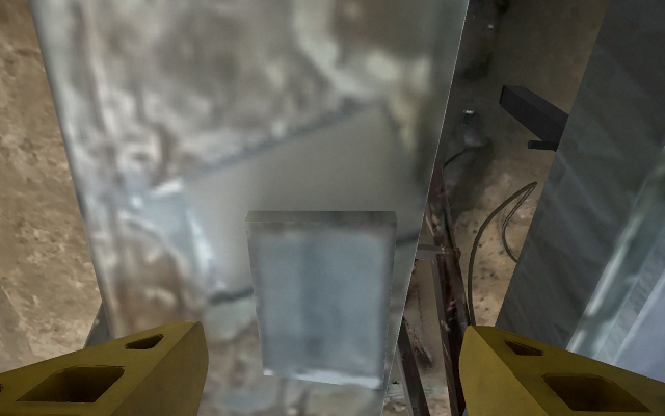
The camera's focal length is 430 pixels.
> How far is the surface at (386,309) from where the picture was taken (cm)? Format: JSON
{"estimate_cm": 9.8}
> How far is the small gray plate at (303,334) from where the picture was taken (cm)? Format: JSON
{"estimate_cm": 10.2}
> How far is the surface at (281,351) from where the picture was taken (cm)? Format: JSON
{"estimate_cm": 10.5}
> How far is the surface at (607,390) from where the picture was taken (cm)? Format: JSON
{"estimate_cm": 6.8}
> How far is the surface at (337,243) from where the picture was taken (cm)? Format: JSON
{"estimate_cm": 8.9}
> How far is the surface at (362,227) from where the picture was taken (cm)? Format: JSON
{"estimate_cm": 8.7}
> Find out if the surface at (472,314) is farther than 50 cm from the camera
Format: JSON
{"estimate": true}
